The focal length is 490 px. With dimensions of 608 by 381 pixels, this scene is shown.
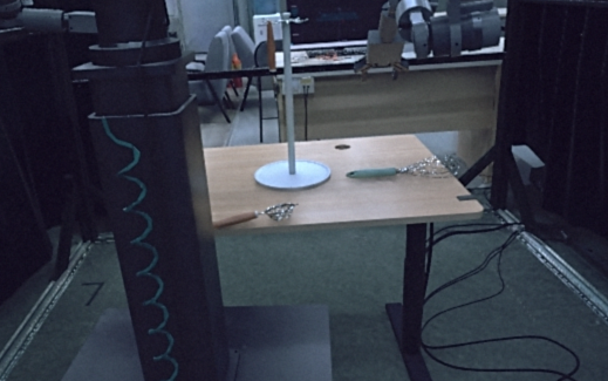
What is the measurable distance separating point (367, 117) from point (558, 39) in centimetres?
97.3

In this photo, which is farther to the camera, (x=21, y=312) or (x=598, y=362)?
(x=21, y=312)

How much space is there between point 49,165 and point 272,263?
1.19 m

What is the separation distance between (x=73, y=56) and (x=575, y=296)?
7.541 feet

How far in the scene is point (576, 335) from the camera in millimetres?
1706

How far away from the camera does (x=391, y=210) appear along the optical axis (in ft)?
3.72

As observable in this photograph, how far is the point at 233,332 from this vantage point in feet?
3.76

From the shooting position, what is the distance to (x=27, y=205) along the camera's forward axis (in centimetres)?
213.6

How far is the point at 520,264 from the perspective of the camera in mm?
2117

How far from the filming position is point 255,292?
78.88 inches

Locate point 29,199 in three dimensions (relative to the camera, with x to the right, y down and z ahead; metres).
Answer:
(-1.225, 0.042, 2.157)

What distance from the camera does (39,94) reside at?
2.18 meters

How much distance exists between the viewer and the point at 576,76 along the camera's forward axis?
2139mm

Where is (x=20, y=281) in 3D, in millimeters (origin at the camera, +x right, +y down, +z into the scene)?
(-1230, 396, 2102)

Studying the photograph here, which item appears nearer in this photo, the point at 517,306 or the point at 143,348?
the point at 143,348

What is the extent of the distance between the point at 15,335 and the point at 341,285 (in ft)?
4.05

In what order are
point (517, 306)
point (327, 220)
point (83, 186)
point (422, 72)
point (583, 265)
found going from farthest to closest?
point (422, 72), point (83, 186), point (583, 265), point (517, 306), point (327, 220)
